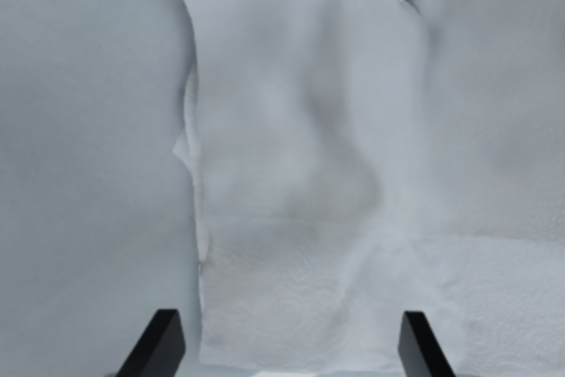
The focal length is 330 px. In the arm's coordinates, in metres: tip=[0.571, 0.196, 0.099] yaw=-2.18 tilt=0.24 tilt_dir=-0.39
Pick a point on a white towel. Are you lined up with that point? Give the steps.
White towel: pixel (330, 86)
Going straight down, the gripper lands at: (300, 266)
Error right in the picture ≈ 0.015 m
Error up in the picture ≈ 0.094 m
Picture right, in the arm's axes = (cos(yaw), sin(yaw)) = (cos(-2.18), sin(-2.18)) = (-0.572, -0.820)
Picture up, in the arm's axes = (-sin(yaw), cos(yaw)) = (0.820, -0.572)
Move = error right × picture right + error up × picture up = 0.015 × (-0.572, -0.820) + 0.094 × (0.820, -0.572) = (0.068, -0.066) m
New position = tip + move = (0.571, 0.196) + (0.068, -0.066) = (0.639, 0.130) m
Distance to move = √(0.068² + (-0.066)²) = 0.095 m
Lined up (within 0.02 m)? 0.095 ≥ 0.02, so no
